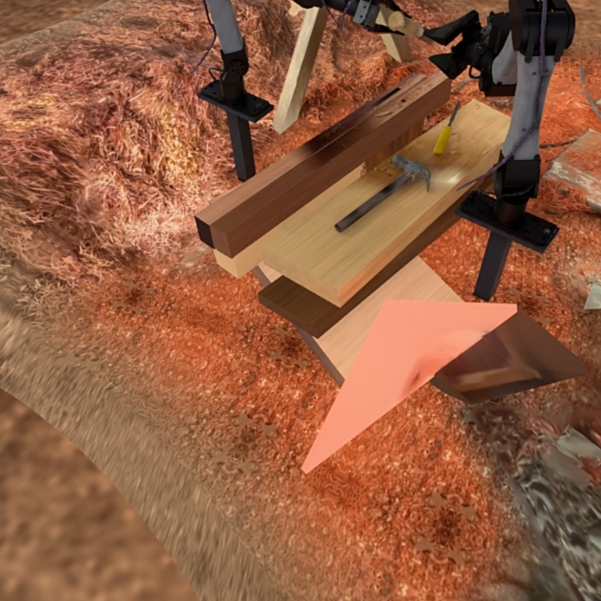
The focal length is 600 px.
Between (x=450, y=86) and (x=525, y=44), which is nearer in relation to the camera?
(x=525, y=44)

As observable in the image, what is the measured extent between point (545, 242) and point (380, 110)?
636mm

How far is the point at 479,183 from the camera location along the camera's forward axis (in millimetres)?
1600

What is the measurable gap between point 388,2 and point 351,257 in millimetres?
627

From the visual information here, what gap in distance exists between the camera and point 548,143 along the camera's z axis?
1.86m

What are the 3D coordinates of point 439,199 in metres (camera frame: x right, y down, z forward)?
(0.320, -0.232, 1.369)

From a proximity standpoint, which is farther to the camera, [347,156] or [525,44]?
[347,156]

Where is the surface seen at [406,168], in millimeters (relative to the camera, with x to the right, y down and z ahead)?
(249, -309, 1403)

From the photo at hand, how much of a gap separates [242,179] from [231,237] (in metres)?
0.49

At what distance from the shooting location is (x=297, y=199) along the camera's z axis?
1.50 meters

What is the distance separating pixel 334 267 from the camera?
1251 millimetres

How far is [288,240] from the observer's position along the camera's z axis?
130.8 cm

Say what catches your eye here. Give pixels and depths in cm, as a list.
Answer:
- wide wooden handled chisel [397, 19]: 143.3 cm
- pale wooden post [300, 62]: 180.9 cm

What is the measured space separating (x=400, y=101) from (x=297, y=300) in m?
0.68

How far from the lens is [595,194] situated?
163.2 cm

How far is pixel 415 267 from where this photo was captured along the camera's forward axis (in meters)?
1.49

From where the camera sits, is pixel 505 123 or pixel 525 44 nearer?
pixel 525 44

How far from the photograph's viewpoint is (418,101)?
1.68 metres
